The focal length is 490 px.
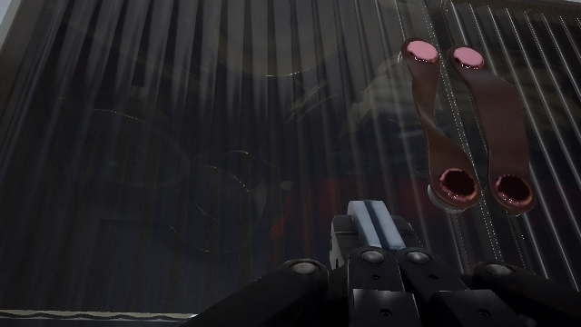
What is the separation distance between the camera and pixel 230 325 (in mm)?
96

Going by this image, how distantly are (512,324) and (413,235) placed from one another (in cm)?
5.7

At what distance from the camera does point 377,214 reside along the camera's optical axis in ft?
0.495

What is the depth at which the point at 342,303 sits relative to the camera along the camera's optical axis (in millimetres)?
116

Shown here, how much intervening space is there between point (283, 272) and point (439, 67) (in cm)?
15.8

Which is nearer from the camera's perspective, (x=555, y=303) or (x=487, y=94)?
(x=555, y=303)

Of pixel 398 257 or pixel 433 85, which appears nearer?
pixel 398 257

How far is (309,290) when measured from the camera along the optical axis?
0.108 metres

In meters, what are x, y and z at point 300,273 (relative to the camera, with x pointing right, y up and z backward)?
(0.002, -0.026, -0.114)

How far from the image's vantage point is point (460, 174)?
197 mm

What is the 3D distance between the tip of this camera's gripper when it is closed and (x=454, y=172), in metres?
0.053

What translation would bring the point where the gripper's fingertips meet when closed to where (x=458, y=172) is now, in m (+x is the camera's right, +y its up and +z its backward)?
(0.043, 0.019, -0.028)

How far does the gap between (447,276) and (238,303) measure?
0.164 feet

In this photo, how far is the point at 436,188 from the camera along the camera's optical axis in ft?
0.636

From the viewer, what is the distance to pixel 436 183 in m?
0.195

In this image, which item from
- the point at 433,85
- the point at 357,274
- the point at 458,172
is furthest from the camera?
the point at 433,85

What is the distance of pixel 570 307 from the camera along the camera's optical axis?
105mm

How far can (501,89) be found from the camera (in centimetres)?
21.9

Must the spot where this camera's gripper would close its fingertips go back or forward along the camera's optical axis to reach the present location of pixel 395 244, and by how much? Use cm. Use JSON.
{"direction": "back", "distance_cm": 3.7}

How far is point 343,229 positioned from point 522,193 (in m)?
0.091

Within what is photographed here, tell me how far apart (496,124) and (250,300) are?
0.148 metres

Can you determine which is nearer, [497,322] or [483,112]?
[497,322]

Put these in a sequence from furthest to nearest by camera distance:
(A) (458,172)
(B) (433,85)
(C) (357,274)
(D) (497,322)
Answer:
(B) (433,85) → (A) (458,172) → (C) (357,274) → (D) (497,322)

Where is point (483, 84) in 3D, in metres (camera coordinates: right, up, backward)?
(0.087, 0.035, -0.223)

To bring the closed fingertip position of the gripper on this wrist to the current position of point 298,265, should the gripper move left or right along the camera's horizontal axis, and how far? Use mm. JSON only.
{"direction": "left", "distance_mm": 22}

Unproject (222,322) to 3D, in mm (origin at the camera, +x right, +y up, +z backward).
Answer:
(-13, -31, -97)
